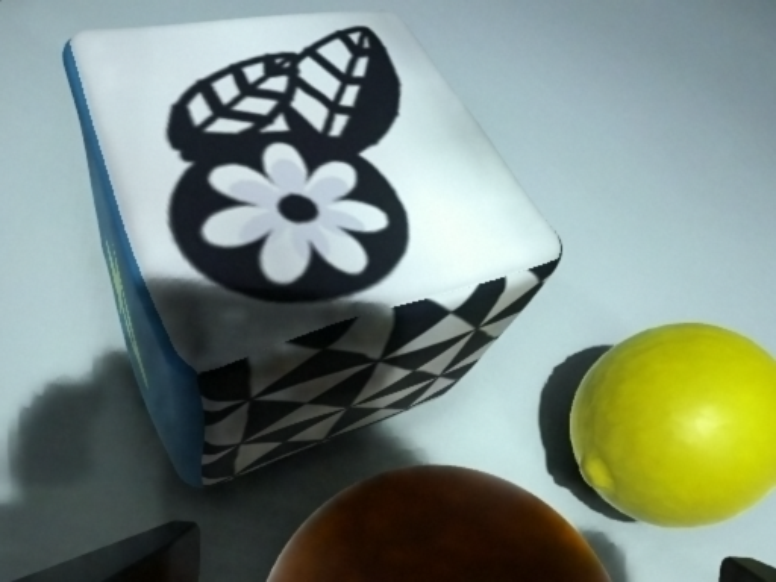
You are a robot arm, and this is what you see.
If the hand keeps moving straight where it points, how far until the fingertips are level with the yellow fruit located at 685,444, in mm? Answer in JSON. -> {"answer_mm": 56}
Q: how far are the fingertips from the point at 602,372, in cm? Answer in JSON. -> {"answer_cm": 9.0}
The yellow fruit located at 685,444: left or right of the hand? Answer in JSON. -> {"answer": "right"}
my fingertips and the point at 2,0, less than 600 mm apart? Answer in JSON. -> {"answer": true}
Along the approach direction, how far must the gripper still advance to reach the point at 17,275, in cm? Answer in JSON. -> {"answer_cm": 7.7}
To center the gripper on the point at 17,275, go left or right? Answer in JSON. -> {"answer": "left"}
